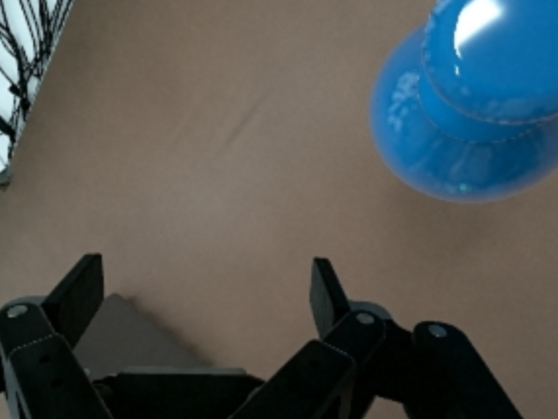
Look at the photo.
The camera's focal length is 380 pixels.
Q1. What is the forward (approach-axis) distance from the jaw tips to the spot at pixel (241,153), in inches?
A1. 17.2

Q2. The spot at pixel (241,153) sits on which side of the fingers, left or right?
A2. right

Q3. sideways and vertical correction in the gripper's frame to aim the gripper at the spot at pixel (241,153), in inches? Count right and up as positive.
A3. [0.5, -1.5]

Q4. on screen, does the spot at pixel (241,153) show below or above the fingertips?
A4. above

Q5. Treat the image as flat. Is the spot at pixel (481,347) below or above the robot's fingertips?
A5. below

